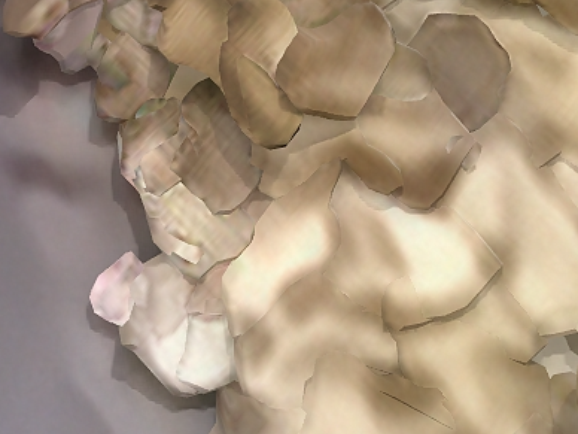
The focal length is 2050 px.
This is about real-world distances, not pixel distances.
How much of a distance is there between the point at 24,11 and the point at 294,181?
2.83 inches

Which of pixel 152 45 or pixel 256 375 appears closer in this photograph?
pixel 256 375

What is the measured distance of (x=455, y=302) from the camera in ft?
1.092

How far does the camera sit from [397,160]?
0.360 metres

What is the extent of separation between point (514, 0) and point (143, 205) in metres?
0.086

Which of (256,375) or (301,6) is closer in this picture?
(256,375)

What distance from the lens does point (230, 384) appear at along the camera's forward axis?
332 millimetres

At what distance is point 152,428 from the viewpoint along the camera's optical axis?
33.0 cm

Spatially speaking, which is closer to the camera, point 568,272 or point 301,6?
point 568,272

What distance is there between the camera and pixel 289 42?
384mm

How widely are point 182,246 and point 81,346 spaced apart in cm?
2.4

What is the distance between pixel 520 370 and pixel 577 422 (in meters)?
0.015

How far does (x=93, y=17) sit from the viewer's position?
40.8cm

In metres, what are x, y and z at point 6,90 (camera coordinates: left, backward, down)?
(0.055, -0.404, -0.025)

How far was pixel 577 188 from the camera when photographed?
1.156 feet

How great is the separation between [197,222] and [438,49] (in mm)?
65

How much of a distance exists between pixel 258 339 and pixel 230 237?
0.093 feet

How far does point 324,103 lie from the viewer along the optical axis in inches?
14.43

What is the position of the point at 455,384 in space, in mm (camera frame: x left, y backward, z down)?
(-26, -320, 26)

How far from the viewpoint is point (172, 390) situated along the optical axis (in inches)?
13.07

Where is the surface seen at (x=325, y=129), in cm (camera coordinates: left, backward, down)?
(-0.7, -37.0, -1.6)
